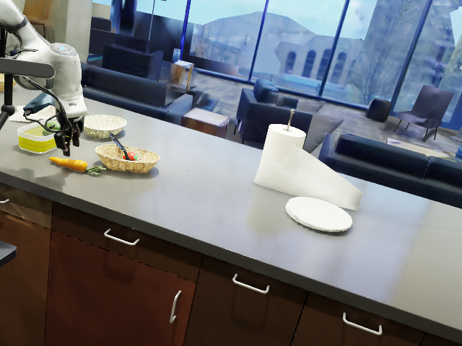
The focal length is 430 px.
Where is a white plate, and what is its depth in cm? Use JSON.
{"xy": [330, 220], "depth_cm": 146.1}
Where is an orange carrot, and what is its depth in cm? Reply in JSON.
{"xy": [82, 164], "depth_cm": 141.5}
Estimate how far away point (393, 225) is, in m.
1.566
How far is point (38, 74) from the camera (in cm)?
88.5
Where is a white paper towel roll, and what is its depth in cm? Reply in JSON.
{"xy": [296, 180], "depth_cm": 161.3}
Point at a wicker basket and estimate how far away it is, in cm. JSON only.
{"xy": [112, 153], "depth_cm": 156.4}
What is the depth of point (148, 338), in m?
1.382
